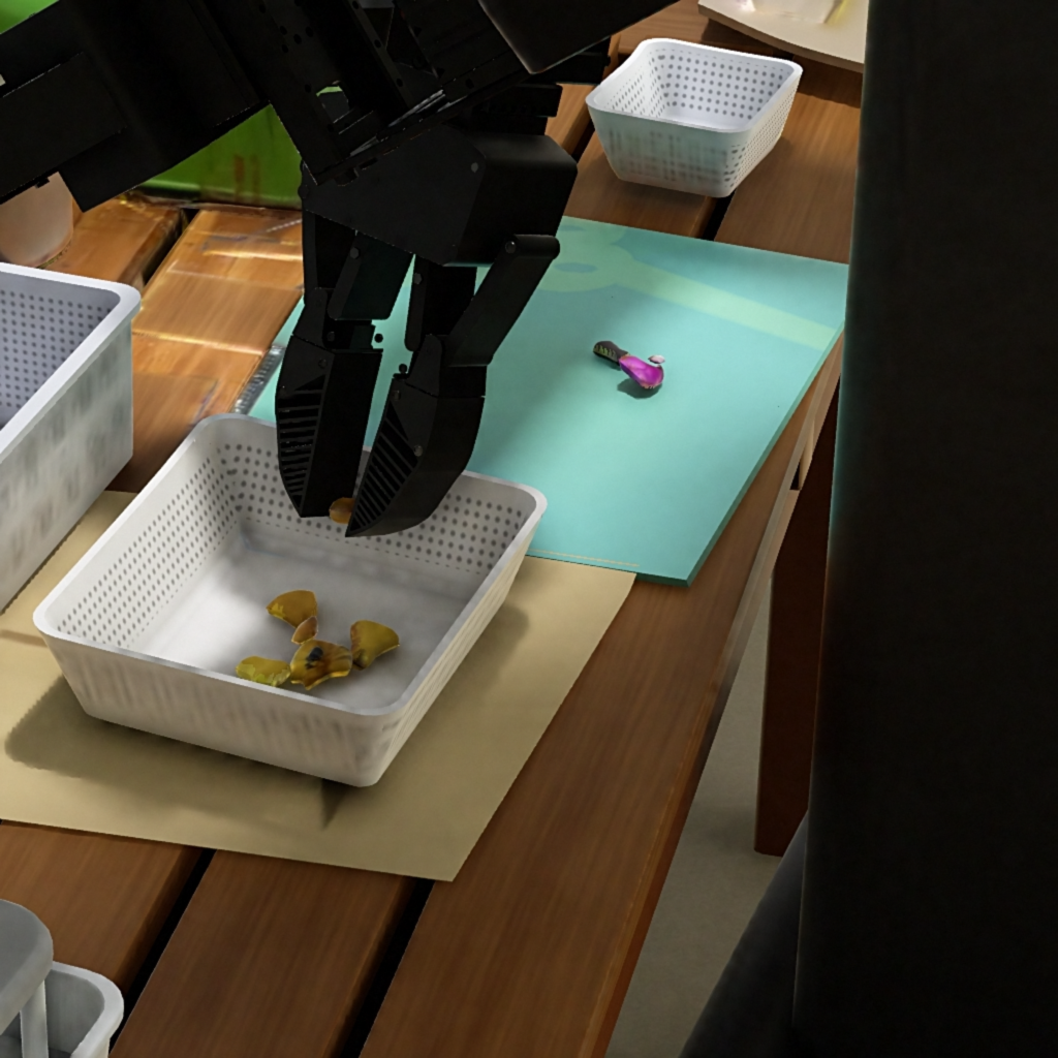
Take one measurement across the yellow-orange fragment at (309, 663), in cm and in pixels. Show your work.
Physical size ≈ 2.1 cm
Opposite edges: (292, 682), (330, 642)
Size in pixels = √((330 - 292)² + (682 - 642)²) = 55 px
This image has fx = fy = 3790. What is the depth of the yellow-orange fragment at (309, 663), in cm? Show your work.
Depth = focal length · physical size / size in pixels = 3790 · 2.1 / 55 = 144.7 cm
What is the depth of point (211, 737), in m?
1.300
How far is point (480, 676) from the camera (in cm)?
135.8
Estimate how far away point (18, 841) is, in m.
1.268
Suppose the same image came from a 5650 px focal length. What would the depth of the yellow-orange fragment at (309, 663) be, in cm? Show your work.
Depth = focal length · physical size / size in pixels = 5650 · 2.1 / 55 = 215.7 cm
